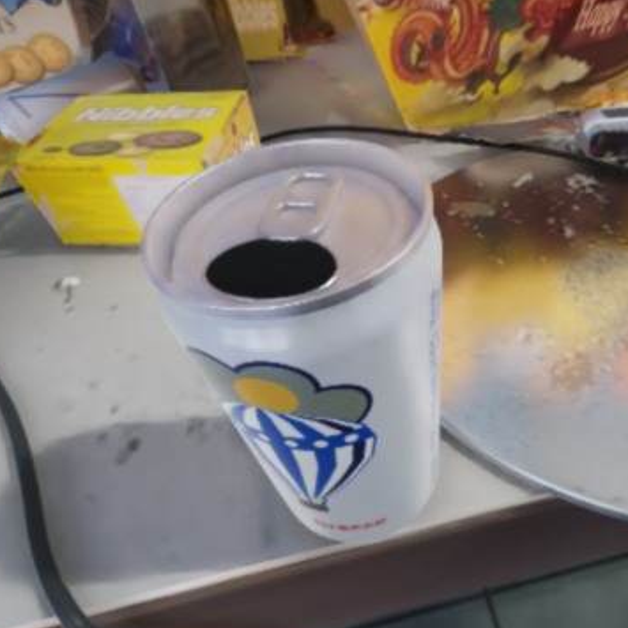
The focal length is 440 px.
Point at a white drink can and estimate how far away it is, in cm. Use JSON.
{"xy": [306, 375], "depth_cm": 7.5}
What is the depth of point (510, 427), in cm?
16.7
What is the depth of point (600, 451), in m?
0.157
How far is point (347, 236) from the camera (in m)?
0.083
